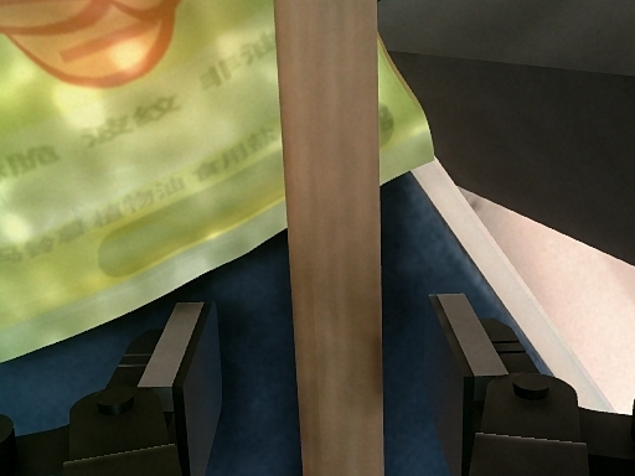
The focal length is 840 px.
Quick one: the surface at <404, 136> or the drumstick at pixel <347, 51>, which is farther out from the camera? The surface at <404, 136>.
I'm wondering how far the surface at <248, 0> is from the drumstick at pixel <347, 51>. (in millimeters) 20 mm.
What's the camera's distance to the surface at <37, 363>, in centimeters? 15.9 cm.
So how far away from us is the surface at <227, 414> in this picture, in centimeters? 17.2 cm.
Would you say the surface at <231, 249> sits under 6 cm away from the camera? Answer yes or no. No.
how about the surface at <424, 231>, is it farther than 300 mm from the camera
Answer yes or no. No.
